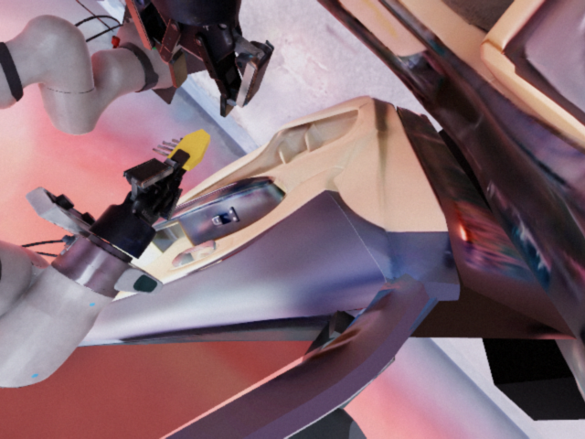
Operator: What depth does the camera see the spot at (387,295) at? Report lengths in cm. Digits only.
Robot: 23.9
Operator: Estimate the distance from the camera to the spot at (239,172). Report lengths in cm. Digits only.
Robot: 104.2
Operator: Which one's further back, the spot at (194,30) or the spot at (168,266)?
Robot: spot at (168,266)
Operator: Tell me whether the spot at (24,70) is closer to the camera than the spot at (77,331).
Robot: No
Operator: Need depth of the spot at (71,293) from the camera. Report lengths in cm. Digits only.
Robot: 29.4
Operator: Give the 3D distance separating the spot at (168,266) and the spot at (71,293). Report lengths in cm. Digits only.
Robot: 28.5
